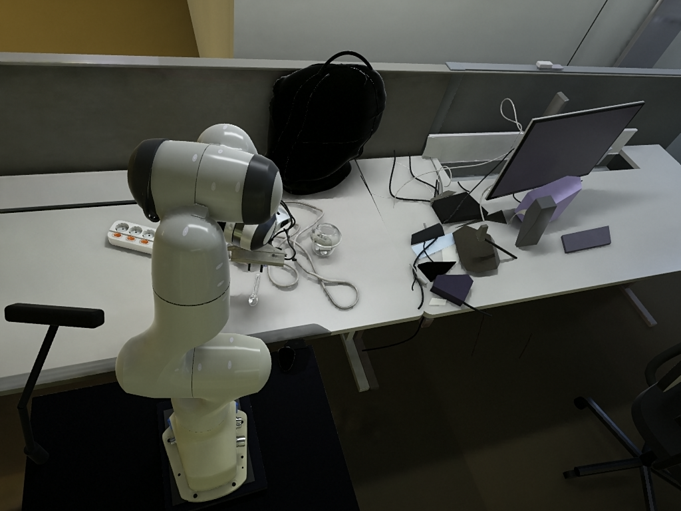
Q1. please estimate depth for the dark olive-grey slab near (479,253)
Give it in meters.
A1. Around 1.6 m

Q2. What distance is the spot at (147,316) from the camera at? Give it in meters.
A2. Around 1.3 m

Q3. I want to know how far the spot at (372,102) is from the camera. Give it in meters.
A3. Around 1.5 m

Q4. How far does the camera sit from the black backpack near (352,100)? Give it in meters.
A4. Around 1.4 m

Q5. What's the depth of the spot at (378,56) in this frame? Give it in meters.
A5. Around 2.1 m

